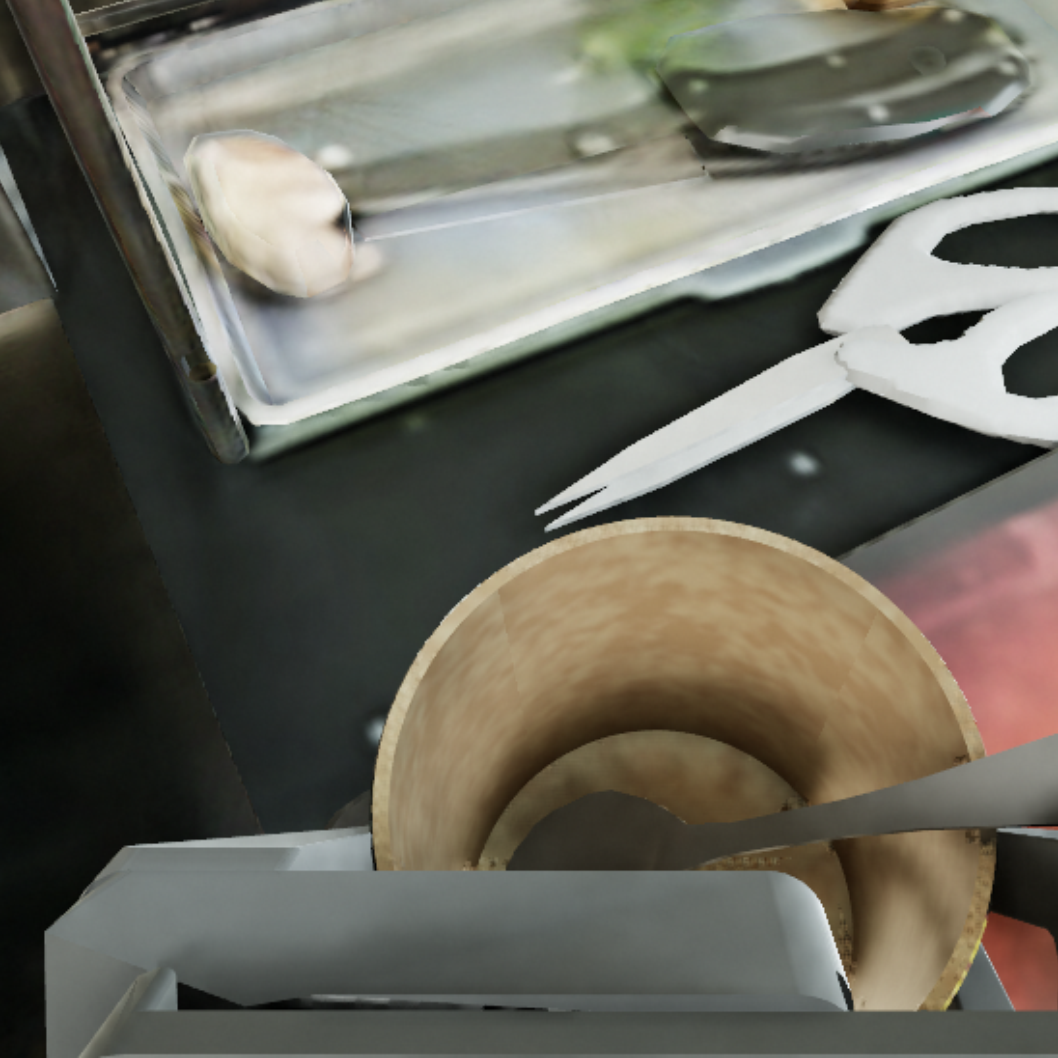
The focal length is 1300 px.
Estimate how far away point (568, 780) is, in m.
0.227
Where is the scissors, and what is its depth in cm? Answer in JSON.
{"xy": [1024, 302], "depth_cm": 34.0}
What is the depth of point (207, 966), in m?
0.113
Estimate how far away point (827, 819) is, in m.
0.173
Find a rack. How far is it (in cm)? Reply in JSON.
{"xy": [431, 56], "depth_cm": 41.7}
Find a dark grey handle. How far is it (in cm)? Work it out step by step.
Location: (765, 66)
Opposite edges: (674, 97), (1021, 52)
Size in pixels = √((1021 − 674)² + (97 − 52)²) = 350 px
Physical size ≈ 11.3 cm
Depth = focal length × physical size ÷ size in pixels = 1300 × 11.3 ÷ 350 = 42.0 cm
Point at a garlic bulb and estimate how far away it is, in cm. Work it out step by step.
Location: (294, 207)
Opposite edges: (185, 154), (351, 265)
Size in pixels = √((351 − 185)² + (265 − 154)²) = 200 px
Physical size ≈ 5.4 cm
Depth = focal length × physical size ÷ size in pixels = 1300 × 5.4 ÷ 200 = 35.1 cm
